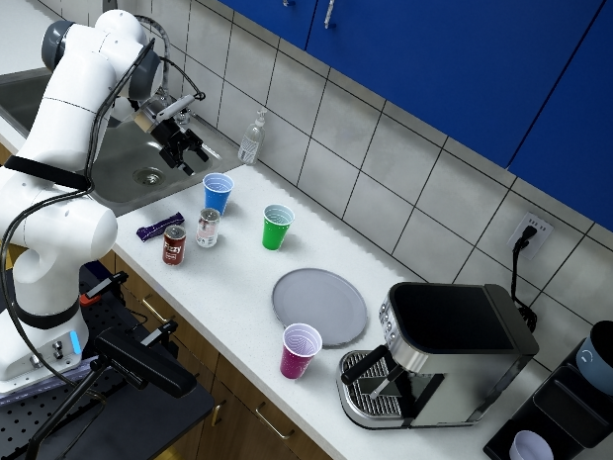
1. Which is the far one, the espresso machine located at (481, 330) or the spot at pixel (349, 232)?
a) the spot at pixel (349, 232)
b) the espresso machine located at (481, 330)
a
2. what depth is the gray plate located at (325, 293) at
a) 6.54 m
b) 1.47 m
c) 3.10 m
b
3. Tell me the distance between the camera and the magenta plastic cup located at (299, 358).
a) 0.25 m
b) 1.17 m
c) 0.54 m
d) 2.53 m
b
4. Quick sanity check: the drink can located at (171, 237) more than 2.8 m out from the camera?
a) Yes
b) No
b
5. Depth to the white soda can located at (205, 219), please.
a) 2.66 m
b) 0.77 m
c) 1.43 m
c
